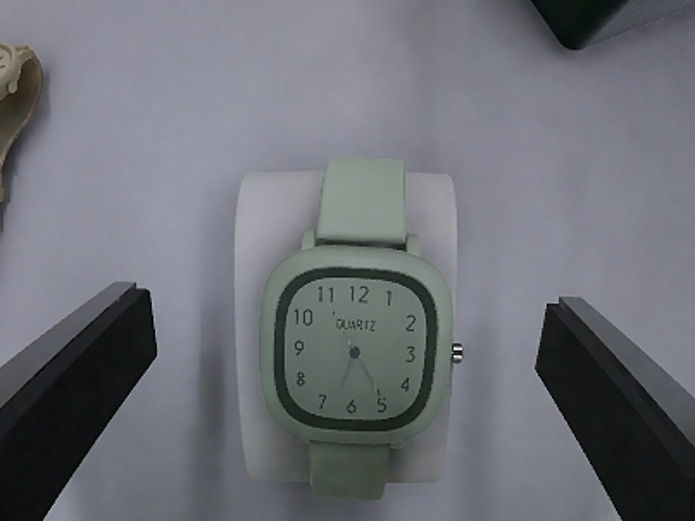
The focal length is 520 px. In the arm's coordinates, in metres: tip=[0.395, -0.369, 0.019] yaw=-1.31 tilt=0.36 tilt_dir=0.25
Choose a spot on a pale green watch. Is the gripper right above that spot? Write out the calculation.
Pale green watch: at (376, 311)
Going straight down, the gripper lands at: (346, 327)
Gap right in the picture ≈ 0.006 m
Gap up in the picture ≈ 0.003 m
Picture right, in the arm's axes = (cos(yaw), sin(yaw)) = (cos(-1.31), sin(-1.31)) = (0.258, -0.966)
Picture up, in the arm's axes = (-sin(yaw), cos(yaw)) = (0.966, 0.258)
Move = gap right × picture right + gap up × picture up = 0.006 × (0.258, -0.966) + 0.003 × (0.966, 0.258) = (0.004, -0.005) m
New position = tip + move = (0.395, -0.369) + (0.004, -0.005) = (0.399, -0.374) m
Distance to move = √(0.004² + (-0.005)²) = 0.006 m
Lined up (within 0.02 m)? 0.006 < 0.02, so yes
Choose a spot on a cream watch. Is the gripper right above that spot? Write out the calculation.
Cream watch: at (12, 71)
Going straight down, the gripper lands at: (346, 327)
Gap right in the picture ≈ -0.098 m
Gap up in the picture ≈ 0.067 m
Picture right, in the arm's axes = (cos(yaw), sin(yaw)) = (cos(-1.31), sin(-1.31)) = (0.258, -0.966)
Picture up, in the arm's axes = (-sin(yaw), cos(yaw)) = (0.966, 0.258)
Move = gap right × picture right + gap up × picture up = -0.098 × (0.258, -0.966) + 0.067 × (0.966, 0.258) = (0.039, 0.112) m
New position = tip + move = (0.395, -0.369) + (0.039, 0.112) = (0.434, -0.257) m
Distance to move = √(0.039² + 0.112²) = 0.119 m
Lined up (within 0.02 m)? 0.119 ≥ 0.02, so no
